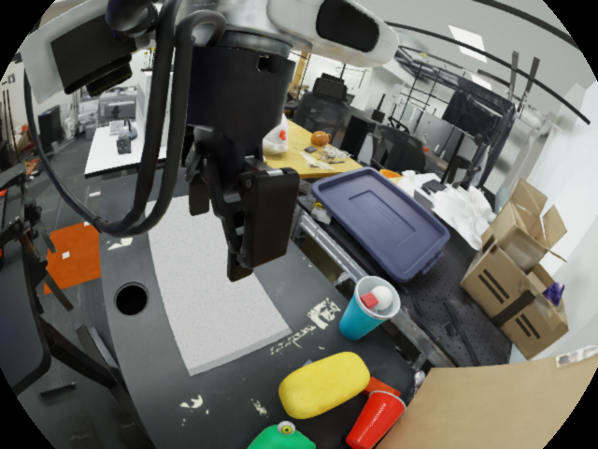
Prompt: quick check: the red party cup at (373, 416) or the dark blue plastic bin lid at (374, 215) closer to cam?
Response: red party cup

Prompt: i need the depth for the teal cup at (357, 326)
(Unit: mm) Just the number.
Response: 392

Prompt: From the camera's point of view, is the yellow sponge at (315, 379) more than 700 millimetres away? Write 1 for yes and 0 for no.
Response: 0

